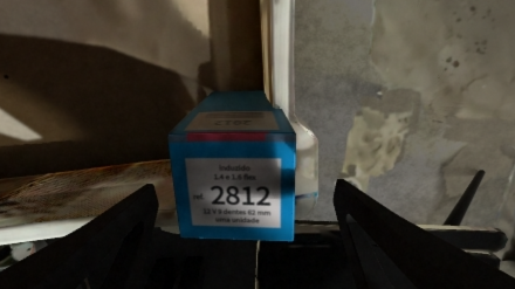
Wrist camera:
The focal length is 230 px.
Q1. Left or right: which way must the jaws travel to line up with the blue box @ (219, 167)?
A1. left

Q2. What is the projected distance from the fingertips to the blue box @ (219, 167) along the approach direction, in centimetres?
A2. approximately 1.3 centimetres

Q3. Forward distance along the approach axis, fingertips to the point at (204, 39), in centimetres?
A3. approximately 15.4 centimetres

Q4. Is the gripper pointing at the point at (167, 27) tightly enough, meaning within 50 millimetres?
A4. nope

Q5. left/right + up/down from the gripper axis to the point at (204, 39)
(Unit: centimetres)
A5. 4.1 centimetres left, then 4.2 centimetres up

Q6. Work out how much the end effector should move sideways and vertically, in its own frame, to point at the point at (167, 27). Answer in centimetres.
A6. 7.3 centimetres left, then 5.3 centimetres up

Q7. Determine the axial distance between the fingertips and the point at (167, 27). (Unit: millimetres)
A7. approximately 155 millimetres

